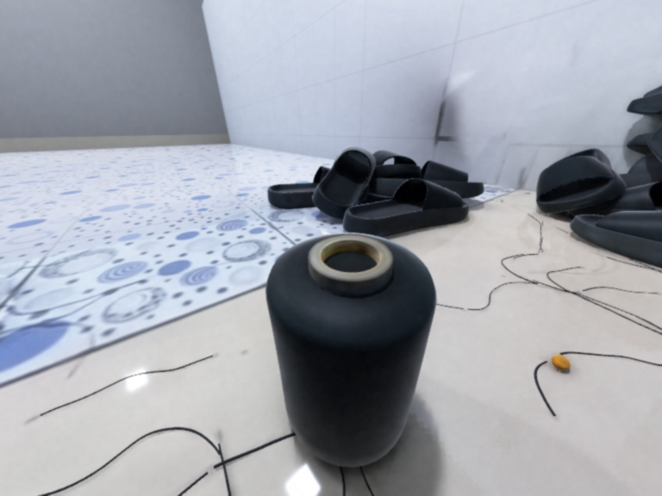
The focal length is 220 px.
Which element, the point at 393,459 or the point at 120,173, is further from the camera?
the point at 120,173

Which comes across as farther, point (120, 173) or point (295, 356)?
point (120, 173)

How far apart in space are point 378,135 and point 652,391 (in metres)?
1.007

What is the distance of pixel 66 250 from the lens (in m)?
0.324

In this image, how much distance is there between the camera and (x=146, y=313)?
0.208 metres

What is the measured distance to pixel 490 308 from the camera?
20.9 cm

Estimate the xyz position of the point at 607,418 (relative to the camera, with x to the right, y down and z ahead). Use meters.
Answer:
(0.163, 0.101, 0.129)

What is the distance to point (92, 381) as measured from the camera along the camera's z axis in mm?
152

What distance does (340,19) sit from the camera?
952mm

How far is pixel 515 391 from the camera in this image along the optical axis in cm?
14.3

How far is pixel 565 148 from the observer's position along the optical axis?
525 mm

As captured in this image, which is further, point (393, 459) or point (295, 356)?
point (393, 459)

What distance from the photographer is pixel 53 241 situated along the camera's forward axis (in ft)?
1.150

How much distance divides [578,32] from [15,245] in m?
1.115

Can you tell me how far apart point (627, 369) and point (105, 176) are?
135.4 centimetres

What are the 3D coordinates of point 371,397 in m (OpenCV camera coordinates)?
(0.015, 0.055, 0.080)

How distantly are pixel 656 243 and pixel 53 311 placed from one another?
0.665 meters
